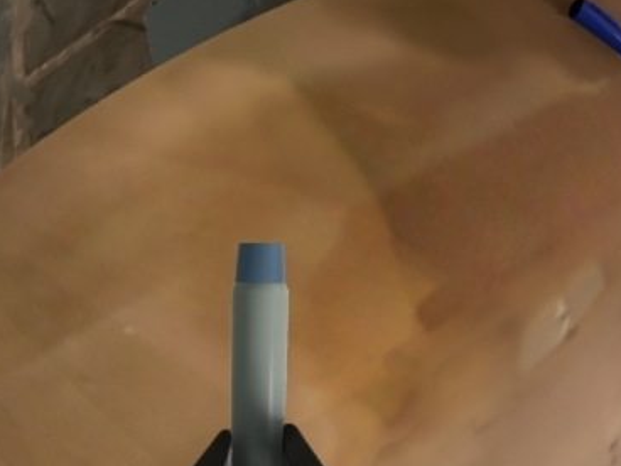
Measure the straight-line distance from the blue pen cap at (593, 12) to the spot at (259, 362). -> 223 mm or so.
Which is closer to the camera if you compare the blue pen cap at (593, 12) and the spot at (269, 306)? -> The closer one is the spot at (269, 306).
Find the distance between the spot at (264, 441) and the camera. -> About 92 mm.
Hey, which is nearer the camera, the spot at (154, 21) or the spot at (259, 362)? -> The spot at (259, 362), by the look of it.
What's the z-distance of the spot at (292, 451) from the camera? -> 82 mm or so.
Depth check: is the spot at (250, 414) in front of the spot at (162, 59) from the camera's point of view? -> yes
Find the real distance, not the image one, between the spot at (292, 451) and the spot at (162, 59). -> About 826 mm.
